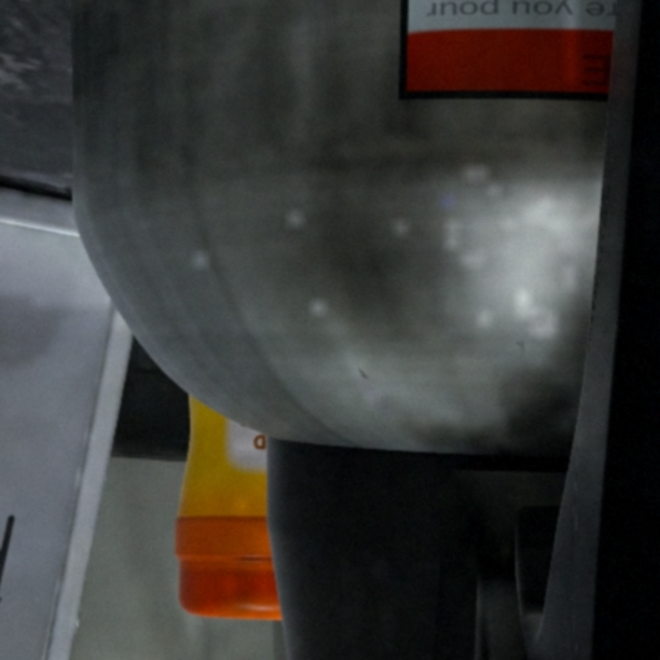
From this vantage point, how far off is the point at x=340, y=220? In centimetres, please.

15.0

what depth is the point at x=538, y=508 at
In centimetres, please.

16.3

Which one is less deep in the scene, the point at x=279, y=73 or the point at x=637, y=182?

point at x=637, y=182

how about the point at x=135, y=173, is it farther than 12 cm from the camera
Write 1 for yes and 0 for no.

1

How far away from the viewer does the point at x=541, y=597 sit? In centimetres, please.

14.5

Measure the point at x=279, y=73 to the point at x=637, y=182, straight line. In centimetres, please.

6.3

